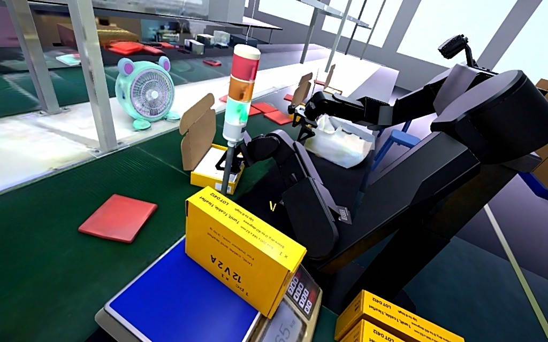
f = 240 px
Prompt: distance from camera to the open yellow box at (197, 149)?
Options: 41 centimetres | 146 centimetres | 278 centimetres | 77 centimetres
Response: 77 centimetres

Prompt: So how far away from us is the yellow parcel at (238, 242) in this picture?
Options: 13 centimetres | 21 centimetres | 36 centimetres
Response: 36 centimetres

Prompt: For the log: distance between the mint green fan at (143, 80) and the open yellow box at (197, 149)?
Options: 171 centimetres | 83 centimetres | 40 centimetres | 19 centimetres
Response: 40 centimetres

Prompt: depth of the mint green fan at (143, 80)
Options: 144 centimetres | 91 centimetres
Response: 91 centimetres

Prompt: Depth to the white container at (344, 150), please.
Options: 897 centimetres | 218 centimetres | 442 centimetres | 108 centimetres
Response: 108 centimetres

